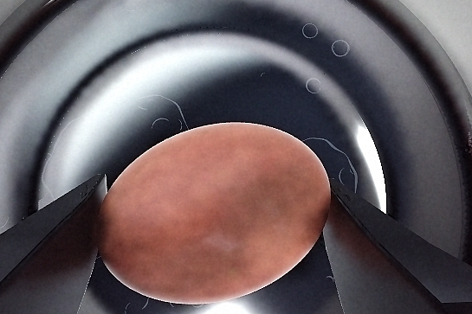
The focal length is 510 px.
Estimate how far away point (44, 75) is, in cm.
18.7
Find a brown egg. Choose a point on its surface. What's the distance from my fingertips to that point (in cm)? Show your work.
Where the fingertips would meet: pixel (213, 197), depth ~ 13.5 cm
Brown egg: pixel (174, 214), depth ~ 10.6 cm
Forward = object depth - fingertip depth = 10.6 - 13.5 = -2.9 cm
Right of the fingertips ~ -0.8 cm
Down from the fingertips ~ -0.1 cm
Distance = sqrt(forward**2 + right**2 + down**2) = sqrt((-2.9)**2 + (-0.8)**2 + (-0.1)**2) = 3.0 cm
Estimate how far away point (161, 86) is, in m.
0.186
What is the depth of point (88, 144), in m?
0.184
